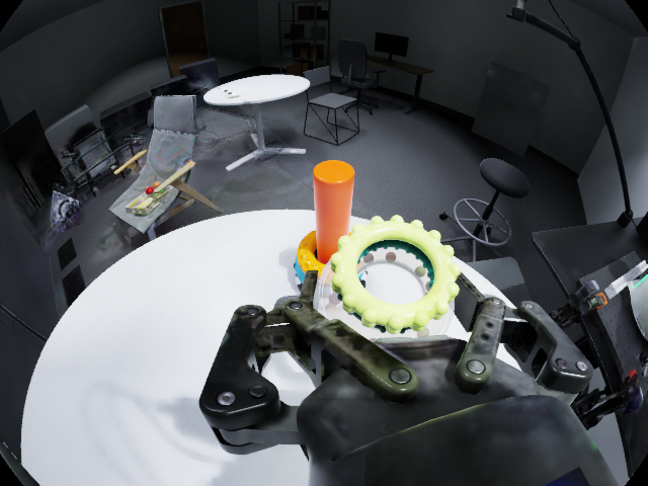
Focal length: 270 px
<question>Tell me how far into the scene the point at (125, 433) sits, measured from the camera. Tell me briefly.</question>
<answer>I'd estimate 8.5 in.</answer>
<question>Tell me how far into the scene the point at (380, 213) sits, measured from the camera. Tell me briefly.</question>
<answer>I'd estimate 82.2 in.</answer>
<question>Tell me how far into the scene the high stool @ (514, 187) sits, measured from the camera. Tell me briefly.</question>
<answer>I'd estimate 47.9 in.</answer>
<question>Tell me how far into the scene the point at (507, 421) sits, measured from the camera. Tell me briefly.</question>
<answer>I'd estimate 1.2 in.</answer>
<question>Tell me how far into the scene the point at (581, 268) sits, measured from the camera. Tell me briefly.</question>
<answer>I'd estimate 15.5 in.</answer>
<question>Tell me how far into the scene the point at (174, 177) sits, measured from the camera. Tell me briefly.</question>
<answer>I'd estimate 56.0 in.</answer>
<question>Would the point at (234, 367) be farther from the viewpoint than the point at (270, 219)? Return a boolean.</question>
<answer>False</answer>
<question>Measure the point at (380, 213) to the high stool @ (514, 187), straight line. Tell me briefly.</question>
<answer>Estimated: 42.5 in.</answer>
